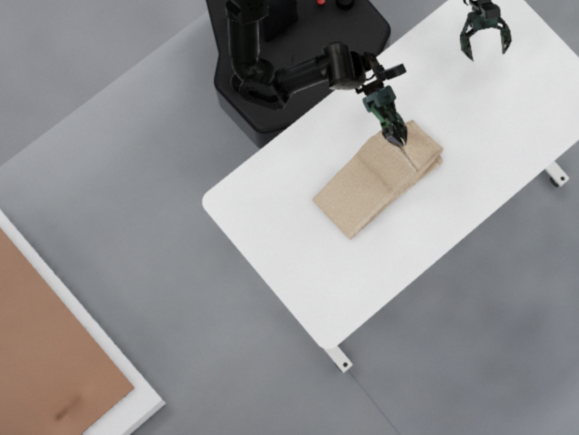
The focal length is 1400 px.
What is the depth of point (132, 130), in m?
5.074
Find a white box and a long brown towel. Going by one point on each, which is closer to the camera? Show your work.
White box: at (136, 408), depth ≈ 464.6 cm
Long brown towel: at (379, 163), depth ≈ 409.4 cm
Depths: 409.4 < 464.6
Closer to the camera: long brown towel
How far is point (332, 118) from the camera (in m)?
4.290
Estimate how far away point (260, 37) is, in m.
4.867
